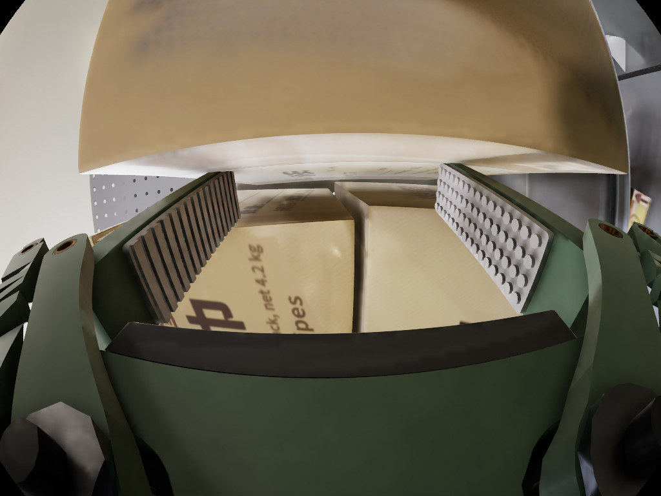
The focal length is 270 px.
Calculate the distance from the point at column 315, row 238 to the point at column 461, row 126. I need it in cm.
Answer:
It's about 11.4 centimeters.
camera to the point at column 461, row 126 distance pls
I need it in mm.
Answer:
46 millimeters from the camera.
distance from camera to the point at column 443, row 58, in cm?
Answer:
Estimated at 4.3 centimeters.
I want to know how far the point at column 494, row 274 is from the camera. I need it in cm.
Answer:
The point at column 494, row 274 sits about 6.4 centimeters away.
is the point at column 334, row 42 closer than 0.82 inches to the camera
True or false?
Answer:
false
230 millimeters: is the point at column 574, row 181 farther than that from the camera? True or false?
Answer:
false
